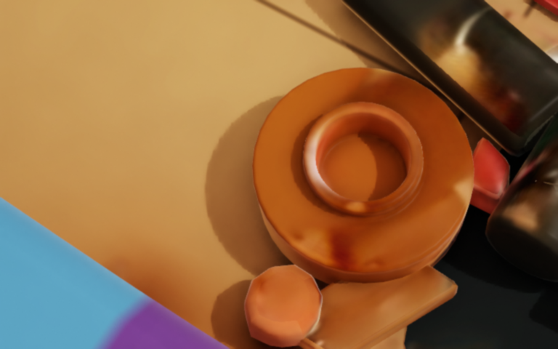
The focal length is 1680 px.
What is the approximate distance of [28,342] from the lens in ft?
3.014

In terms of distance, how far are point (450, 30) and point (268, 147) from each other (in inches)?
6.10

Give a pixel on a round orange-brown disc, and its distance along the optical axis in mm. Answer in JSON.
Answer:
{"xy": [374, 162], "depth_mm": 1155}

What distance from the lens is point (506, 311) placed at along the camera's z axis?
113.8cm

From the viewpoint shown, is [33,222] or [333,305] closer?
[33,222]

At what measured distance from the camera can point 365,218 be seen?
111.4 cm

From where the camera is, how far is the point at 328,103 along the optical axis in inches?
45.47

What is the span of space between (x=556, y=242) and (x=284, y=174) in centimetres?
18.7

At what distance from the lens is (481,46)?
116.9 cm

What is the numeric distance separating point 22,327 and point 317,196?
0.879ft

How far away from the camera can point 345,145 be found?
1162 millimetres

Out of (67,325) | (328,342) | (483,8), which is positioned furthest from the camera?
(483,8)

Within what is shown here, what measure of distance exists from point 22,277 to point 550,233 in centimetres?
35.3

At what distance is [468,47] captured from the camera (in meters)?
1.170

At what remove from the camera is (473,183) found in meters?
1.132

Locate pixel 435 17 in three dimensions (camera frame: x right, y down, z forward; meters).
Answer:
(0.110, -0.111, 1.184)

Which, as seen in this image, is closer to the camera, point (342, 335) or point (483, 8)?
point (342, 335)

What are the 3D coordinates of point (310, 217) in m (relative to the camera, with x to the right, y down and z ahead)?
(0.021, 0.029, 1.119)
